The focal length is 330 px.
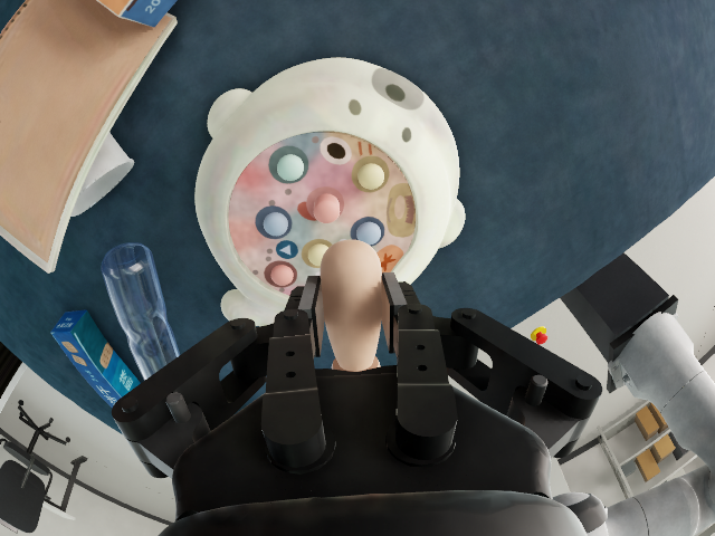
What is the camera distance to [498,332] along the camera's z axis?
0.321ft

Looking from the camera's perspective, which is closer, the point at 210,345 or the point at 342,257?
the point at 210,345

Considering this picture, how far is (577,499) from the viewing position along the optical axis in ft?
0.82

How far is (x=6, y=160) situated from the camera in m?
0.13

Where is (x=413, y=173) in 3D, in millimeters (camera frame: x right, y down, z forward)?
(38, -64, 215)

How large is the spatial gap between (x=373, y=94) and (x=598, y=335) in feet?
2.09

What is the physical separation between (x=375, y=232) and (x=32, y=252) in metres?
0.26

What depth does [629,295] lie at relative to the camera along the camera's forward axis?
46.7cm

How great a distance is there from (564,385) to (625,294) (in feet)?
1.98

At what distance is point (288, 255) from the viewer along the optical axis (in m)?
0.24

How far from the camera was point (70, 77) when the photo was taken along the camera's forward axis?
0.14 m

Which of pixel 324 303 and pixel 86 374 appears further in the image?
pixel 86 374

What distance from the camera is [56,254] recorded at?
0.551 ft

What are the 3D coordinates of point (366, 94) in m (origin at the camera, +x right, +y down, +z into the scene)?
(0.006, -0.113, 0.194)

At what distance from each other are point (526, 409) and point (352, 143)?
0.18 meters

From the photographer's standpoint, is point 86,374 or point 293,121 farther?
point 86,374

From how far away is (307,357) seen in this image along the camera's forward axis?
0.08 m

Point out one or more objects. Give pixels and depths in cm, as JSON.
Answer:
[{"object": "blue cookie box", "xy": [88, 355], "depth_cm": 31.0}, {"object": "hammer", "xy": [351, 324], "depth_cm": 14.4}, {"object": "clear plastic bottle", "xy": [152, 354], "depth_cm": 29.5}]
